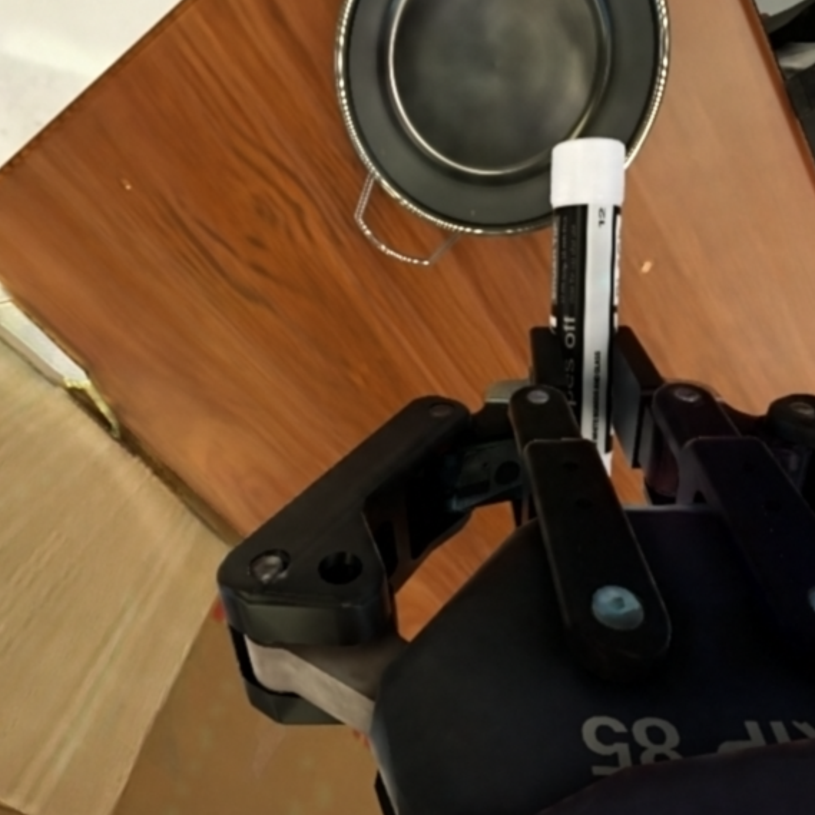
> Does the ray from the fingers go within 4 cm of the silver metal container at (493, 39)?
no
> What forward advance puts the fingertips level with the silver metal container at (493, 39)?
About 0.108 m, forward only.
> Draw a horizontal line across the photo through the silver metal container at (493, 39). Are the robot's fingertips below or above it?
In the photo, the robot's fingertips are below the silver metal container at (493, 39).
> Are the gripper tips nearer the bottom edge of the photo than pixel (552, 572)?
No.
